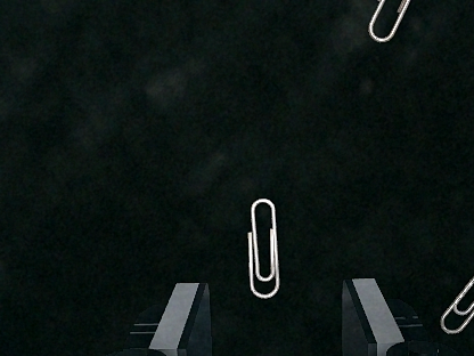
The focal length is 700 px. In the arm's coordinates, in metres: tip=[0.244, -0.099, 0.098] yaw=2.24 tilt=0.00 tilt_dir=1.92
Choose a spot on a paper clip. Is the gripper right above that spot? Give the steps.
Paper clip: pixel (274, 269)
Where the gripper would land: (274, 264)
Offset right in the picture ≈ -0.001 m
Offset up in the picture ≈ -0.001 m
Picture right, in the arm's axes = (cos(yaw), sin(yaw)) = (cos(2.24), sin(2.24)) = (-0.620, 0.784)
Picture up, in the arm's axes = (-sin(yaw), cos(yaw)) = (-0.784, -0.620)
Move = offset right × picture right + offset up × picture up = -0.001 × (-0.620, 0.784) + (-0.001) × (-0.784, -0.620) = (0.001, 0.000) m
Goal = tip + move = (0.244, -0.099) + (0.001, 0.000) = (0.245, -0.099) m
Distance to move = √(0.001² + 0.000²) = 0.001 m
Lined up (within 0.02 m)? 0.001 < 0.02, so yes
